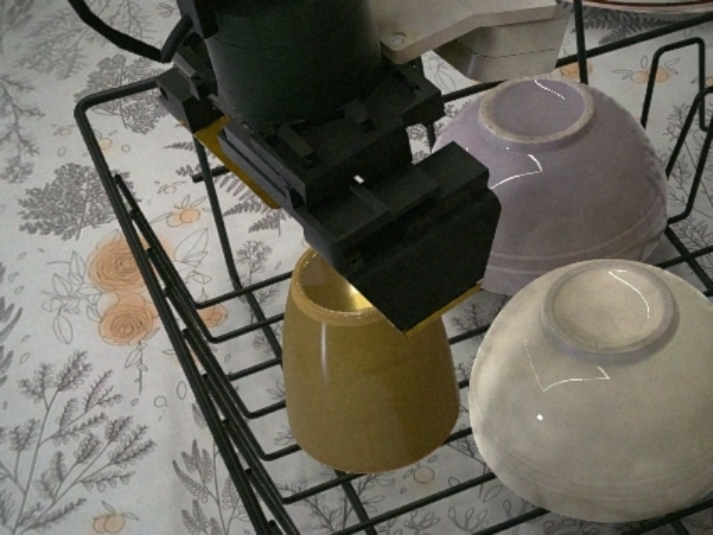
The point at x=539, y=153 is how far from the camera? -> 726 mm.
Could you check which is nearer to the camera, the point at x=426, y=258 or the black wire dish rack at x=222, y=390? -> The point at x=426, y=258.
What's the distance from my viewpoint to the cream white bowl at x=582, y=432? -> 634 mm.
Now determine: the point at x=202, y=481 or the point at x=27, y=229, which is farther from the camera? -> The point at x=27, y=229.
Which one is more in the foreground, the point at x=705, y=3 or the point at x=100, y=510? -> The point at x=100, y=510.
